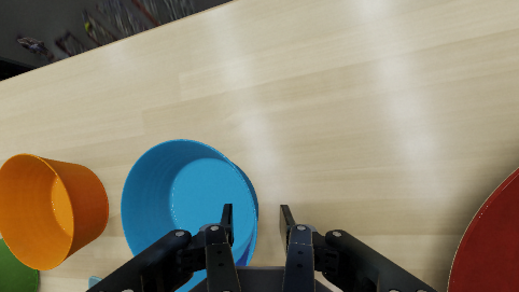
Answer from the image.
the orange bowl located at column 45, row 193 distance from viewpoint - 11.3 inches
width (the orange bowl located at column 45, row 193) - 4.5 inches
